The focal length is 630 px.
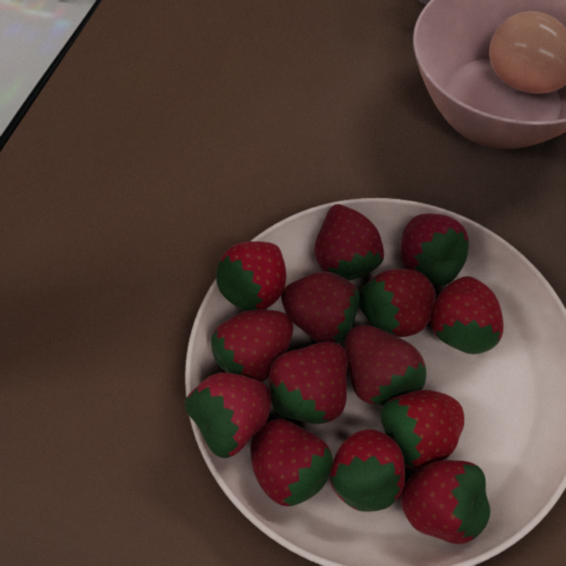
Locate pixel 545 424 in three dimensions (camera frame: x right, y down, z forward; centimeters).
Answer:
(12.0, 6.5, 28.8)

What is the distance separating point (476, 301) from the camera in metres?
0.289

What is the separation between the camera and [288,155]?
14.90 inches

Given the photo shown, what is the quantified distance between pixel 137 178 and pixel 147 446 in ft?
0.527

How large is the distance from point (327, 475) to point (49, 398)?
0.474 ft

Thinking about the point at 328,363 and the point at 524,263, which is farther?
the point at 524,263

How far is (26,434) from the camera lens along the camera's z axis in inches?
12.01

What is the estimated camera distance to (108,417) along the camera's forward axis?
0.307 meters

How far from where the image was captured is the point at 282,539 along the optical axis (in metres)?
0.257

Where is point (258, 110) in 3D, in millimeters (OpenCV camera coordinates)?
(-15, -109, 397)

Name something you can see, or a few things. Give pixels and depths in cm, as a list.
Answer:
- strawberry (228, 428): 26.1 cm

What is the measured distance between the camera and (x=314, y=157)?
37.7 cm

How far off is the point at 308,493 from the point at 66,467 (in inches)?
4.63

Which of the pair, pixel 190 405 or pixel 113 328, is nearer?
pixel 190 405

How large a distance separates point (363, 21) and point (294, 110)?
0.092 metres

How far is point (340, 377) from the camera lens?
27.9 centimetres

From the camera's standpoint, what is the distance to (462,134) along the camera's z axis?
1.235 ft
